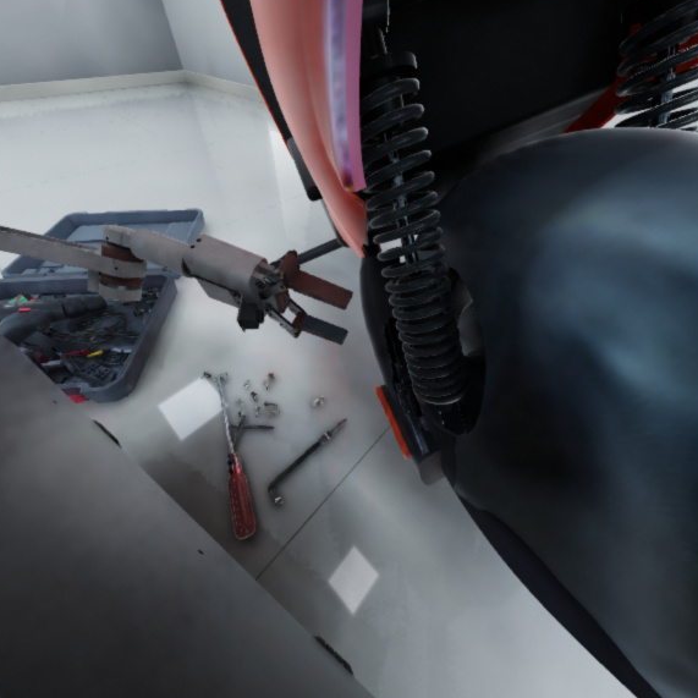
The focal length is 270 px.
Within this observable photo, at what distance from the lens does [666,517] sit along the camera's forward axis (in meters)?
0.116

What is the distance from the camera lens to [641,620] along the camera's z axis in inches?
5.56

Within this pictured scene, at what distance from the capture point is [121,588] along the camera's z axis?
0.079 metres

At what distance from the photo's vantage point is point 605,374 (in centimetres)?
12.4

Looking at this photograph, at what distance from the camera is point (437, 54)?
0.178 meters

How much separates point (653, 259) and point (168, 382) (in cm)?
62.2

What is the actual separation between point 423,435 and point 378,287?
0.179 meters

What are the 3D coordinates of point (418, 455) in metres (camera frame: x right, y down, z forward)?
(0.066, 0.099, 0.267)

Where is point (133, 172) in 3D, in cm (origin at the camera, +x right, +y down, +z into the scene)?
(-91.6, -75.4, 110.8)

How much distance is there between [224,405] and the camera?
0.473 meters

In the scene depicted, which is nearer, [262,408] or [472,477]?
[472,477]

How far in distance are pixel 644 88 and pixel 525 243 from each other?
7.58 inches

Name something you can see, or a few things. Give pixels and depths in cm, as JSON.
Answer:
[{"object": "red handled screwdriver", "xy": [237, 478], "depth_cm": 39.7}]

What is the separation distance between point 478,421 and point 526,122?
24.7cm

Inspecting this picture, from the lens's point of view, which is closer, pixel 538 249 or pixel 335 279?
pixel 538 249

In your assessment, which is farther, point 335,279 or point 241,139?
point 241,139

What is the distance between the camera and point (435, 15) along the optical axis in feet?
0.542

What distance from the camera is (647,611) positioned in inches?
5.36
